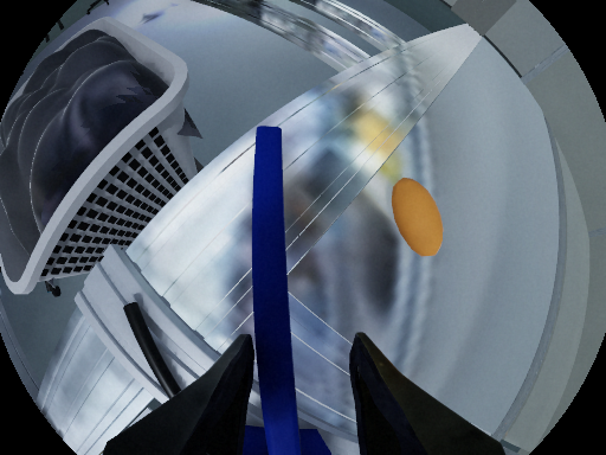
[request] Which has more distance from the camera: the black pen @ <155, 357> or point <174, 428>?
Options: point <174, 428> | the black pen @ <155, 357>
[reply] the black pen @ <155, 357>
[request] The blue dustpan @ <269, 250> is it farther from camera than point <420, 401>?
Options: No | Yes
[reply] Yes
[request] Estimate the extra distance from the camera to point <406, 231> compared with point <262, 384>.
Options: 113 mm | 46 mm | 72 mm
[reply] 46 mm
[request] How far is point <285, 311> from me, looking through this camera?
Options: 102 mm | 327 mm | 183 mm
[reply] 102 mm
[request] How far back from the lens is point <378, 453>?
Options: 51 mm | 35 mm | 17 mm | 24 mm
[reply] 51 mm
